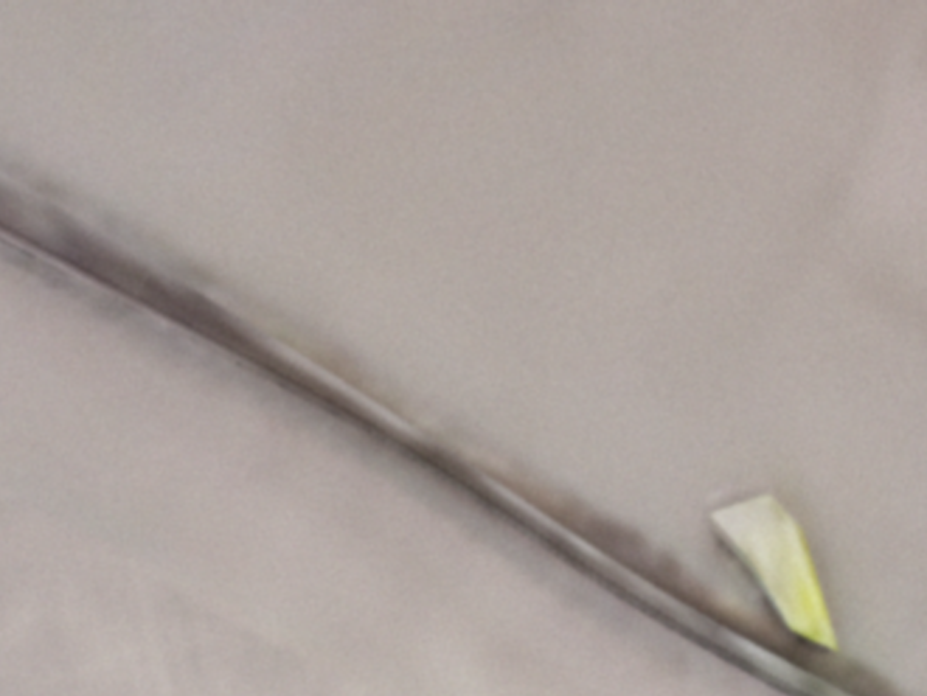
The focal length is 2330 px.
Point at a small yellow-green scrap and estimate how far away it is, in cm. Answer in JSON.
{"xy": [782, 548], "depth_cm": 47.2}
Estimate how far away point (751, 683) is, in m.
0.470
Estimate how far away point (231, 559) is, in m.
0.456
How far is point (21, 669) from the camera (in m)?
0.443
